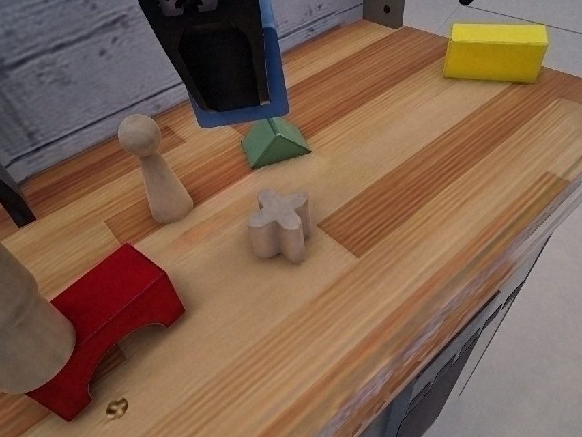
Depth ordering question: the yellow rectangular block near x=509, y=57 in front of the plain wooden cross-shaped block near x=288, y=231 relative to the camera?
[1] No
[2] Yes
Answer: [1]
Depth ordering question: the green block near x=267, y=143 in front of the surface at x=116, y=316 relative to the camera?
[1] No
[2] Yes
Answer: [1]
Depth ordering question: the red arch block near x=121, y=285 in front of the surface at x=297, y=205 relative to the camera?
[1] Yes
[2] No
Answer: [1]
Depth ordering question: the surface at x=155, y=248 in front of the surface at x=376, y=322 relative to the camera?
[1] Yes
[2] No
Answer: [2]
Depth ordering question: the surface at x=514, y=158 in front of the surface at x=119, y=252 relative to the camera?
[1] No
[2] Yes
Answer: [1]
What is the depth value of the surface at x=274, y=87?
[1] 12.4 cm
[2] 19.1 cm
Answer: [1]
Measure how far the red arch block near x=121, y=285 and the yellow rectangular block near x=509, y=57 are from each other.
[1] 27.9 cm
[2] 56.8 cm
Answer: [1]
